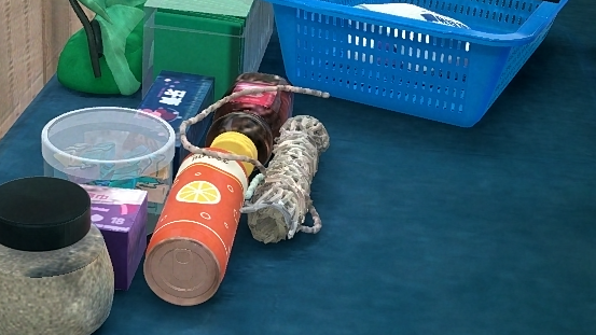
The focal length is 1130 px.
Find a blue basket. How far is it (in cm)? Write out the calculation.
Pixel: (319, 25)
Endpoints: (278, 36), (545, 36)
Size in pixels = 545 - 278 = 267 px
Actual size ≈ 24.6 cm
Depth = focal length · actual size / size in pixels = 1130 · 24.6 / 267 = 104.1 cm
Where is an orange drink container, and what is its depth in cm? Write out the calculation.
Pixel: (199, 185)
Endpoints: (158, 219), (233, 239)
Size in pixels = √((233 - 158)² + (239 - 219)²) = 78 px
Actual size ≈ 5.5 cm
Depth = focal length · actual size / size in pixels = 1130 · 5.5 / 78 = 79.7 cm
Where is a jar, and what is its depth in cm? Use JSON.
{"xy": [56, 299], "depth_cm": 69.7}
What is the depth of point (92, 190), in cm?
82.1
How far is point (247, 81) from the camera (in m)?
1.01
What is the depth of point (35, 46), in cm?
226.3
